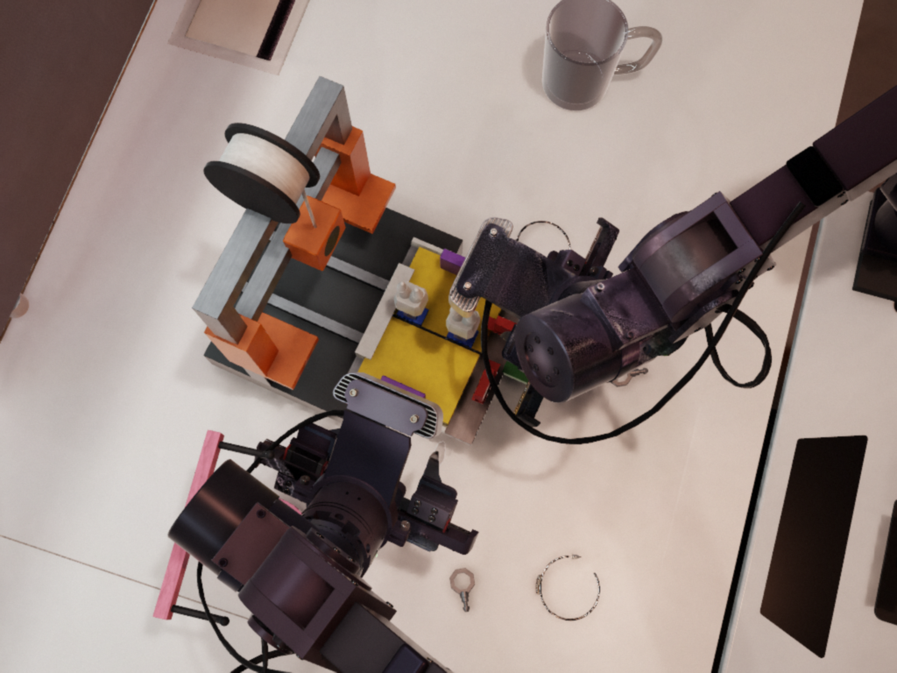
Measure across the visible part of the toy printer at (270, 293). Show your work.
Physical span ≈ 23.0 cm
Edges: (219, 367), (367, 157)
Span in pixels = √((367 - 219)² + (367 - 157)²) = 257 px
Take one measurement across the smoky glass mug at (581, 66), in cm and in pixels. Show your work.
Physical span ≈ 11.0 cm
Edges: (557, 105), (619, 7)
Span in pixels = √((619 - 557)² + (105 - 7)²) = 116 px
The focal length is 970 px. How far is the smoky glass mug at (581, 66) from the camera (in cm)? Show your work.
Distance = focal length · physical span / span in pixels = 970 · 11.0 / 116 = 92.0 cm
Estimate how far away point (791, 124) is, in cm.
96.2
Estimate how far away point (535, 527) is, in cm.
85.6
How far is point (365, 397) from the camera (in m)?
0.655
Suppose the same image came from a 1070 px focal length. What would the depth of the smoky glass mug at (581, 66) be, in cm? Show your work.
Distance = focal length · physical span / span in pixels = 1070 · 11.0 / 116 = 101.5 cm
